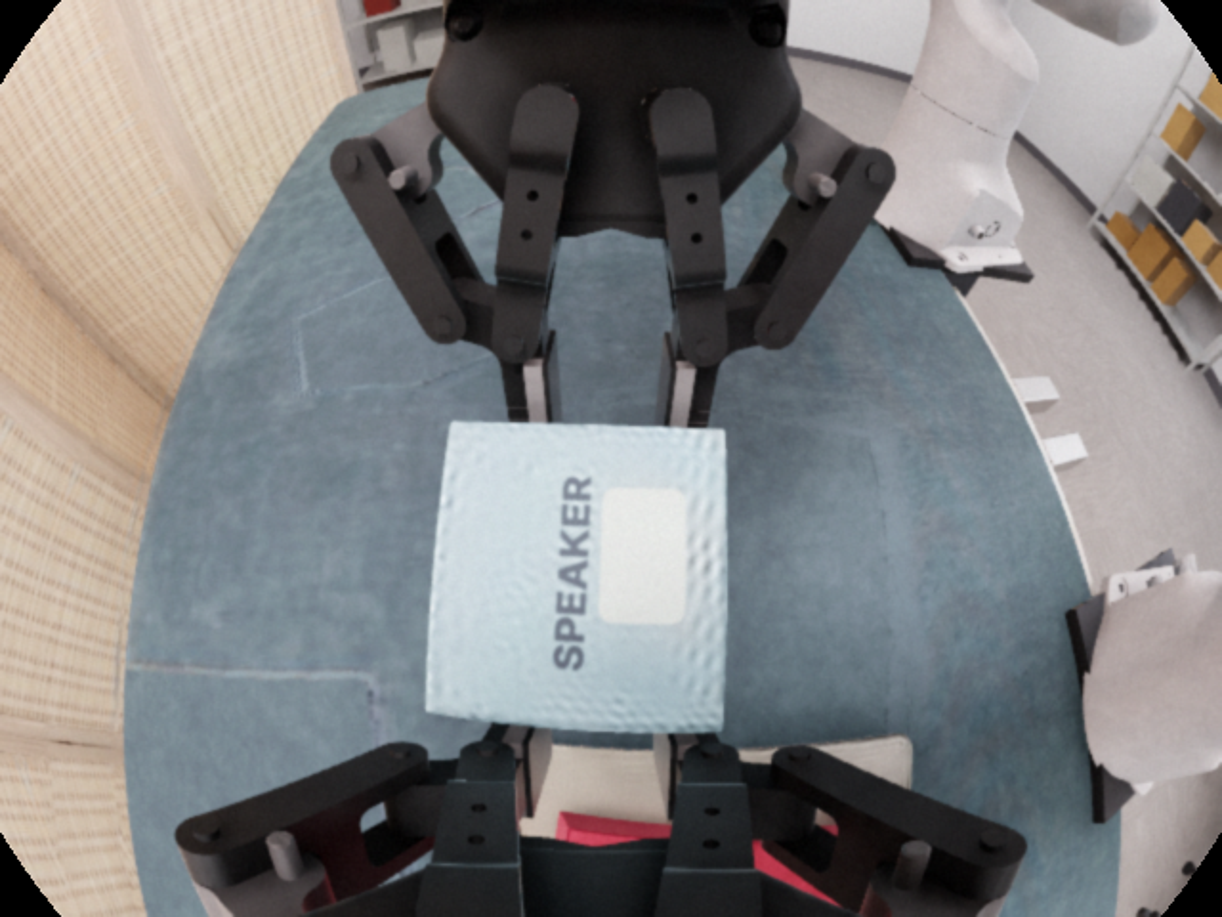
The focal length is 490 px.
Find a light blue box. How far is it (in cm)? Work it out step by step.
Pixel: (535, 526)
Endpoints: (431, 572), (727, 582)
Size in the image = √((727 − 431)² + (582 − 572)²) = 296 px
Actual size ≈ 6.8 cm
Distance from the camera = focal length × actual size / size in the image = 490 × 6.8 / 296 = 11.3 cm
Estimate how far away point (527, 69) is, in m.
0.079
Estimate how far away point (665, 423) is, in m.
0.138
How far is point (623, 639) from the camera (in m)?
0.103
